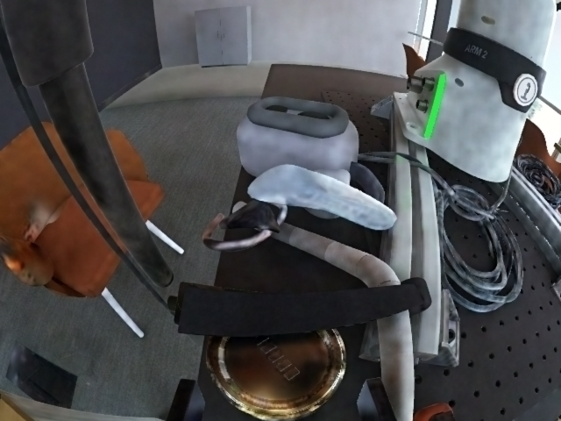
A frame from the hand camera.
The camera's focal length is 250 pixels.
What's the depth of the grey cable coil @ (457, 191) in this frame?
Answer:
22.6 centimetres
What's the depth of the headset @ (294, 153) in this frame?
Answer:
23.2 centimetres
What's the depth of the spot at pixel (251, 186) in this frame?
Answer:
19.7 centimetres
What's the depth of the spot at pixel (485, 121) in this frame?
Answer:
18.2 centimetres
